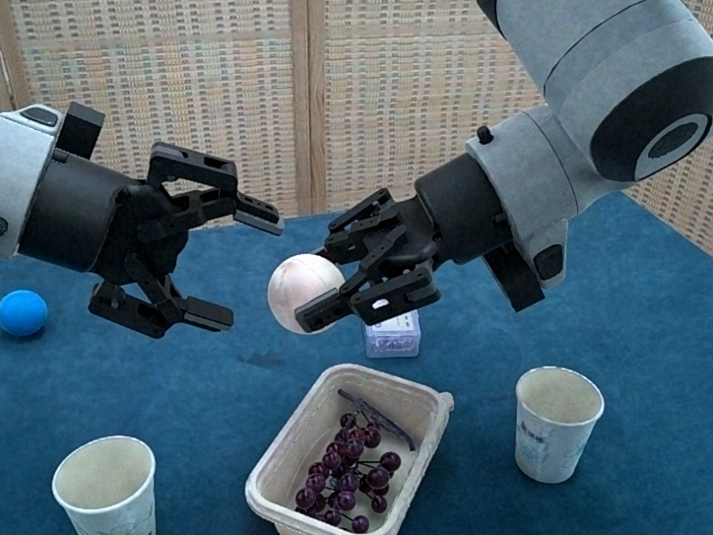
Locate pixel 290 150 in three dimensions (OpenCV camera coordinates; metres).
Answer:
(-0.127, -0.224, 1.356)

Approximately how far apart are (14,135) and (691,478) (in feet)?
2.02

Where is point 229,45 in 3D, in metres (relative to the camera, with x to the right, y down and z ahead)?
(-0.218, -0.382, 1.223)

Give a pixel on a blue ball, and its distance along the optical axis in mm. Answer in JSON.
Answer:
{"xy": [30, 307], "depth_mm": 771}

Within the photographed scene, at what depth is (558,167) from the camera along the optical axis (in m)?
0.49

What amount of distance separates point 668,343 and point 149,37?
0.92 meters

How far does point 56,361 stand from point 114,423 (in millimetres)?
126

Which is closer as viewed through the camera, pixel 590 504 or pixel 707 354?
pixel 590 504

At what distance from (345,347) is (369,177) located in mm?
694

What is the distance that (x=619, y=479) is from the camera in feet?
2.09

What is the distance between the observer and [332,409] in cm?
66.9

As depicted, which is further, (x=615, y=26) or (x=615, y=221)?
(x=615, y=221)

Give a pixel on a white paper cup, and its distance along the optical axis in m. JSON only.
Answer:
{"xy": [556, 393], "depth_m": 0.648}

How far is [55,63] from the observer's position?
45.82 inches

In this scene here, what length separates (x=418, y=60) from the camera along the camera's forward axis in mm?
1314

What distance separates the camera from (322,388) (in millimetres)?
653

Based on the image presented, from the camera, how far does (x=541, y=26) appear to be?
1.409 ft

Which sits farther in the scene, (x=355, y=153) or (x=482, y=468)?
(x=355, y=153)

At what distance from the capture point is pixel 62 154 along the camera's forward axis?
46.8cm
